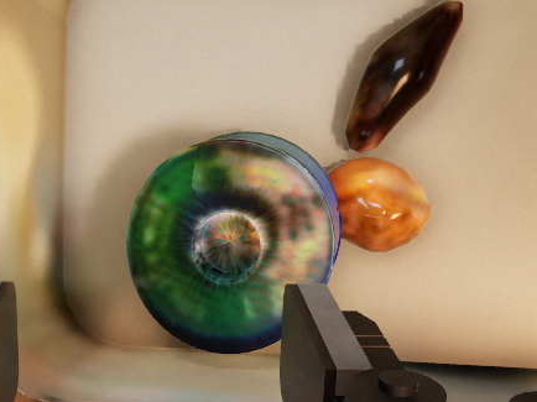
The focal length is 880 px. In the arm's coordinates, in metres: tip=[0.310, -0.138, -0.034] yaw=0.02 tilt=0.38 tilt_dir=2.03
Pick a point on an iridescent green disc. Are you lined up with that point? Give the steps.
Iridescent green disc: at (264, 217)
Going straight down, the gripper lands at: (190, 323)
Error right in the image ≈ 0.018 m
Error up in the image ≈ 0.025 m
Image right, in the arm's axes = (cos(yaw), sin(yaw)) = (cos(0.02), sin(0.02)) = (1.000, 0.020)
Image up, in the arm's axes = (-sin(yaw), cos(yaw)) = (-0.020, 1.000)
Move = error right · image right + error up · image up = 0.018 · (1.000, 0.020) + 0.025 · (-0.020, 1.000) = (0.017, 0.025) m
Goal = tip + move = (0.310, -0.138) + (0.017, 0.025) = (0.327, -0.113) m
Distance to move = √(0.017² + 0.025²) = 0.030 m
Lined up (within 0.02 m)? 0.030 ≥ 0.02, so no
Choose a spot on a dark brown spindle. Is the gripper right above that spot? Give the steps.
Dark brown spindle: at (376, 104)
Going straight down, the gripper lands at: (190, 323)
Error right in the image ≈ 0.045 m
Error up in the image ≈ 0.054 m
Image right, in the arm's axes = (cos(yaw), sin(yaw)) = (cos(0.02), sin(0.02)) = (1.000, 0.020)
Image up, in the arm's axes = (-sin(yaw), cos(yaw)) = (-0.020, 1.000)
Move = error right · image right + error up · image up = 0.045 · (1.000, 0.020) + 0.054 · (-0.020, 1.000) = (0.044, 0.055) m
Goal = tip + move = (0.310, -0.138) + (0.044, 0.055) = (0.354, -0.083) m
Distance to move = √(0.044² + 0.055²) = 0.070 m
Lined up (within 0.02 m)? 0.070 ≥ 0.02, so no
